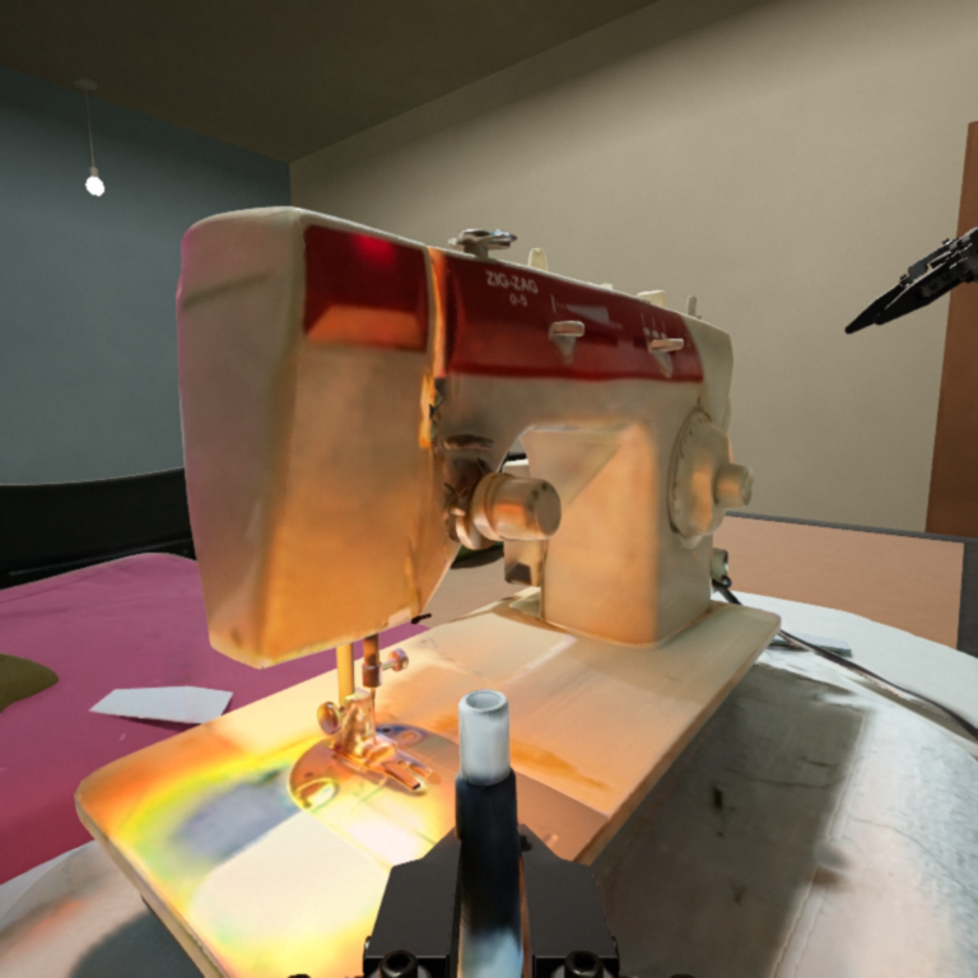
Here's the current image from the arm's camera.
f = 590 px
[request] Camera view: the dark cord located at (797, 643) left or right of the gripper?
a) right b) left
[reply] a
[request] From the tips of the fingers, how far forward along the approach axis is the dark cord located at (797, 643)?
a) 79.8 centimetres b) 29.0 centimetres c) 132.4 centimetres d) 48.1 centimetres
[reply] b
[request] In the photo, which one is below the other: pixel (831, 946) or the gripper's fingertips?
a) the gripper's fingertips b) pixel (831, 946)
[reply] b
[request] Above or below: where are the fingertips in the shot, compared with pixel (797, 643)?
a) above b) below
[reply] b
